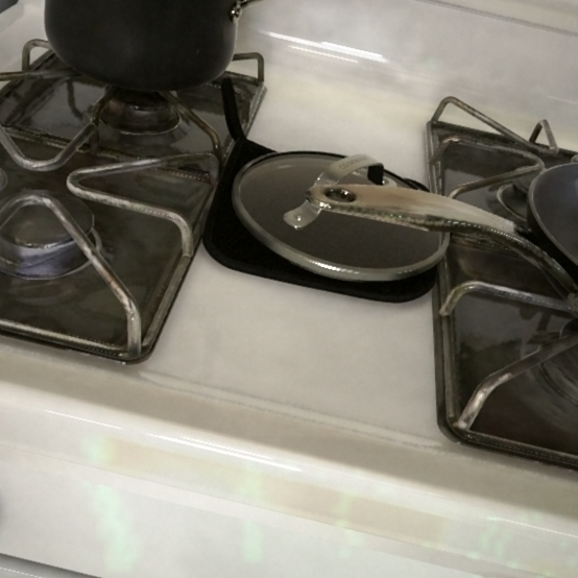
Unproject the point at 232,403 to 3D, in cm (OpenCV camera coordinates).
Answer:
(-3.0, 6.0, 38.3)

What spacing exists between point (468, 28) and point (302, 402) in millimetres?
527

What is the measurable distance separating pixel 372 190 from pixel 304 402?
0.413ft

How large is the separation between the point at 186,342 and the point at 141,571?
13.0cm

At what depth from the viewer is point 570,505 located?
0.371 m

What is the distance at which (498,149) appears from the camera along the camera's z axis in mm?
651

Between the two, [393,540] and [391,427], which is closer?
[393,540]

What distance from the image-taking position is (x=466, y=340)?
1.682 feet

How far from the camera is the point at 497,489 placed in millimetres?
369

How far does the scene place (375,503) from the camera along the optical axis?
36.6 centimetres

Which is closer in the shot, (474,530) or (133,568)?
(474,530)

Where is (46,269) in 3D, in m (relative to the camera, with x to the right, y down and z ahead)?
(-0.160, -0.013, 0.473)

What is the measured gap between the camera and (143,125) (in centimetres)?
65.5

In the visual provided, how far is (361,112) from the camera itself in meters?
0.752

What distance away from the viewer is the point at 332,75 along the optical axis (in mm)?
800

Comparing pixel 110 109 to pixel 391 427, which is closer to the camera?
pixel 391 427

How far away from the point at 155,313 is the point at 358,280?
141 millimetres
